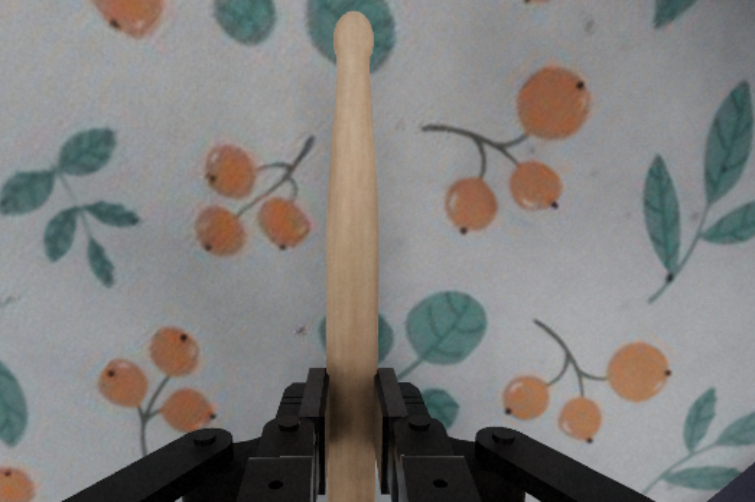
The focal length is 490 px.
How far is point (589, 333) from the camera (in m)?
0.210
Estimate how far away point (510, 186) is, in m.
0.196
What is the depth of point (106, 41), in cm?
18.0
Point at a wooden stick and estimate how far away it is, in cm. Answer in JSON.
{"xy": [344, 367], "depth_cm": 14.4}
